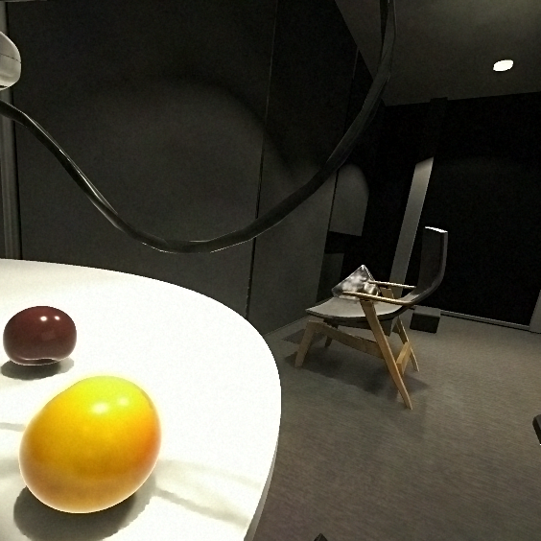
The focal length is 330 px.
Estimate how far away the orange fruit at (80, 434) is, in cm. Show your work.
Physical size ≈ 5.3 cm
Edge pixels: (47, 401), (136, 490)
Apparent size = √((136 - 47)² + (490 - 401)²) = 126 px
Distance from the camera = focal length · physical size / apparent size = 330 · 5.3 / 126 = 13.9 cm
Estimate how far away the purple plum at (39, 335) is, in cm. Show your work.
Physical size ≈ 4.9 cm
Edge pixels: (39, 306), (39, 365)
Apparent size = 365 - 306 = 59 px
Distance from the camera = focal length · physical size / apparent size = 330 · 4.9 / 59 = 27.4 cm
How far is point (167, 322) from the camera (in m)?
0.43
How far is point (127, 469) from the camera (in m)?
0.14
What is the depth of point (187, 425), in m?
0.22
